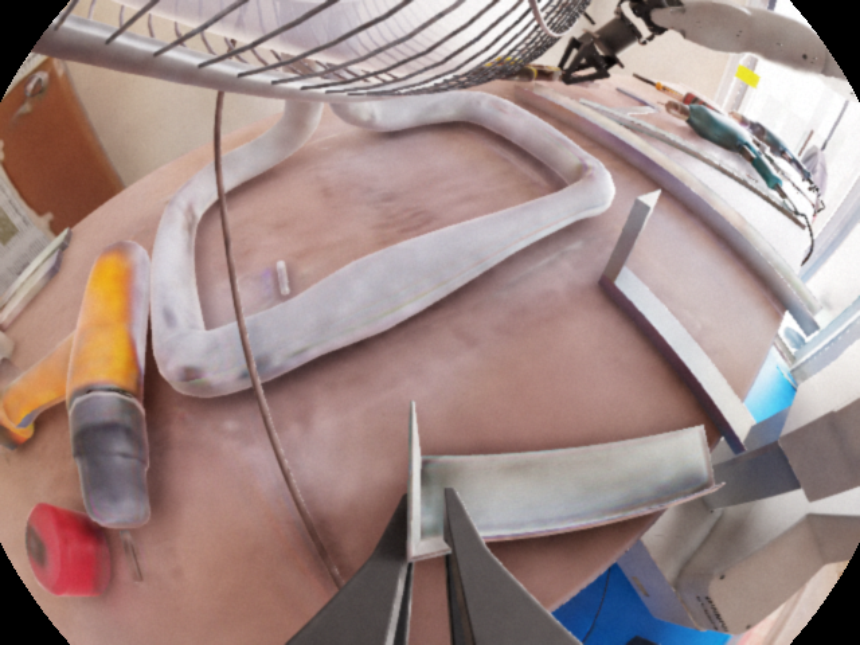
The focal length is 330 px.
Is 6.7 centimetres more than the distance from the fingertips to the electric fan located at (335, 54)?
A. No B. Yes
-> A. No
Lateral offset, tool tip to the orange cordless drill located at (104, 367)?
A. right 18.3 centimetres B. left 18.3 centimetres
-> B. left 18.3 centimetres
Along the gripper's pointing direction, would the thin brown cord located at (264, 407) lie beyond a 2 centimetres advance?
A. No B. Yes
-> B. Yes
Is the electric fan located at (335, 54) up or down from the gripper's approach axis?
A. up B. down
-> A. up
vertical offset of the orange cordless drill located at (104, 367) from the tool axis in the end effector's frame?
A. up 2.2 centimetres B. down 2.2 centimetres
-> A. up 2.2 centimetres
